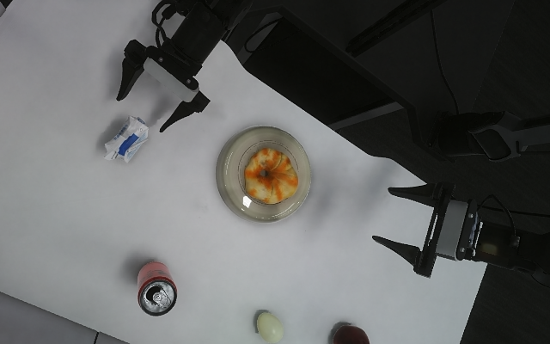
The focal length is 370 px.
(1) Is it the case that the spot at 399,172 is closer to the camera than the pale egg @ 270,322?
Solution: no
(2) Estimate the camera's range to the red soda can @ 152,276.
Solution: The camera sees the red soda can @ 152,276 at a depth of 56.2 cm.
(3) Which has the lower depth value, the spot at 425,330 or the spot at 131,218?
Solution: Between the spot at 425,330 and the spot at 131,218, the lens is nearest to the spot at 131,218.
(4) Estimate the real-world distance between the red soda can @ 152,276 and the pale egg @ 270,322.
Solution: The pale egg @ 270,322 lies at a distance from the red soda can @ 152,276 of about 27.1 cm.
